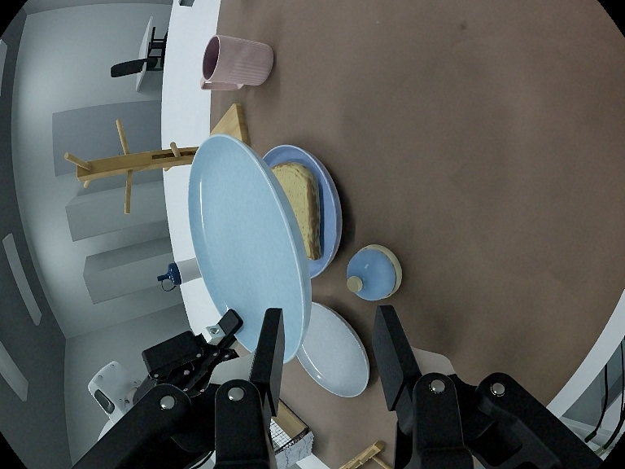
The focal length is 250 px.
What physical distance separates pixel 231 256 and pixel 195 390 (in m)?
0.167

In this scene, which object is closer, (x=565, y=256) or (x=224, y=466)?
(x=224, y=466)

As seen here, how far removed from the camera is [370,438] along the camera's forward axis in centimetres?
37.3

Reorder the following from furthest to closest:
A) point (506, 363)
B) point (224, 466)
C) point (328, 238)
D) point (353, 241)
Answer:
point (328, 238) > point (353, 241) > point (506, 363) > point (224, 466)

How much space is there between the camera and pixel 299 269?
123 millimetres

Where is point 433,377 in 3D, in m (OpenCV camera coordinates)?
(0.033, 0.039, 0.056)

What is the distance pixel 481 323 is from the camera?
207 mm

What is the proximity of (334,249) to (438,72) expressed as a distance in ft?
0.756

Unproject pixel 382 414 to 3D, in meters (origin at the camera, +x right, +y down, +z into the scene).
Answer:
(0.116, 0.297, 0.337)

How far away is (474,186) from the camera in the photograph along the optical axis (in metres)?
0.193

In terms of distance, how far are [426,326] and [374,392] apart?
170 mm

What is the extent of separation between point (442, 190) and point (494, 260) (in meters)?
0.084

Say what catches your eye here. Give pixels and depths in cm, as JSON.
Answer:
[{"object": "small light blue dome", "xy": [373, 281], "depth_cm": 25.9}, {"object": "light blue plate", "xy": [234, 187], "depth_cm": 18.4}, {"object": "wooden plate rack", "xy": [373, 451], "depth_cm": 33.9}, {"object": "pink mug", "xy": [254, 65], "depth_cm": 33.4}, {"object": "pale grey plate", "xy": [345, 353], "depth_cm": 36.7}, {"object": "wooden mug rack", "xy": [173, 157], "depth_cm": 42.1}]

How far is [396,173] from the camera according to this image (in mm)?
251

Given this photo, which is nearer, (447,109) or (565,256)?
(565,256)

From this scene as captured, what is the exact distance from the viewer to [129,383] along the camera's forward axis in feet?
0.729

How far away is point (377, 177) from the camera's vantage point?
0.888 feet

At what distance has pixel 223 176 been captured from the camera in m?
0.195
